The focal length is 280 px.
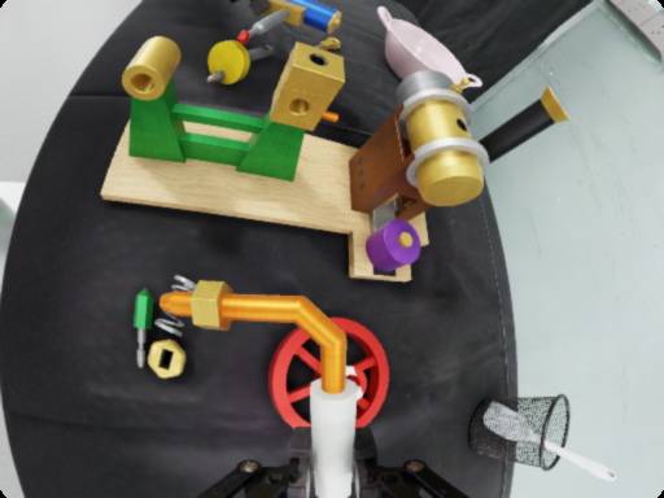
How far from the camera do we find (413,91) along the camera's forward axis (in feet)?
0.64

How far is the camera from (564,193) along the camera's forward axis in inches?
19.71

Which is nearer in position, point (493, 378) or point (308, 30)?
point (493, 378)

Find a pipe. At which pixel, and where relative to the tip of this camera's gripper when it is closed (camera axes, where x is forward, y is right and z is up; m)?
(332,394), offset (-0.011, 0.000, 0.031)

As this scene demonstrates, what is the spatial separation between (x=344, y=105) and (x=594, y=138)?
23.55 inches

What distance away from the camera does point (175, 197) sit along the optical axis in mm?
192

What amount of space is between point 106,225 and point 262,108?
190 mm

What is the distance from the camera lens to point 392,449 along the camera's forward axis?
0.22 meters

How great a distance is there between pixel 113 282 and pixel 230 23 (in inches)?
14.08

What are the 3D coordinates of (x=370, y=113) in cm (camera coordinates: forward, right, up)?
(33.5, 4.9, 17.5)

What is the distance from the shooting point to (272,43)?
0.30 m

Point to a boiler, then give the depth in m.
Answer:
(441, 171), 0.170 m

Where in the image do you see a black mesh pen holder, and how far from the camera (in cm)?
(479, 428), 24.8 cm

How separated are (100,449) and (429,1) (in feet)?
3.51

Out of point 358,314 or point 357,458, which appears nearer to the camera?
point 357,458

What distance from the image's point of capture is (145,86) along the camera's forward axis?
12.2 centimetres

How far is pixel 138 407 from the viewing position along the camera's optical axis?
146 millimetres

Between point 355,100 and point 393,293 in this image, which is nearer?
point 393,293

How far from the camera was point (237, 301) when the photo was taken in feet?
0.26

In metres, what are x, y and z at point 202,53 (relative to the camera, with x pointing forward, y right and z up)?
(0.254, -0.152, 0.230)
